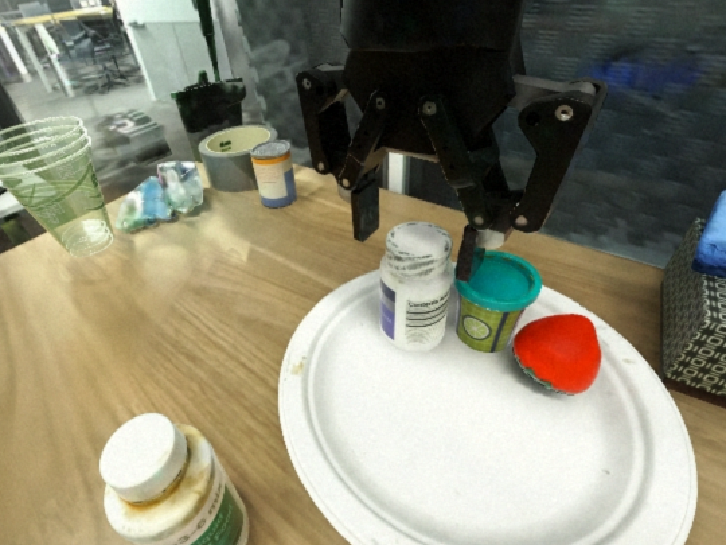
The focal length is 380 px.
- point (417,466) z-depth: 218mm
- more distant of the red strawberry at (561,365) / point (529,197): the red strawberry at (561,365)
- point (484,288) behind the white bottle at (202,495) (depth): 111mm
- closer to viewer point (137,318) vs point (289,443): point (289,443)
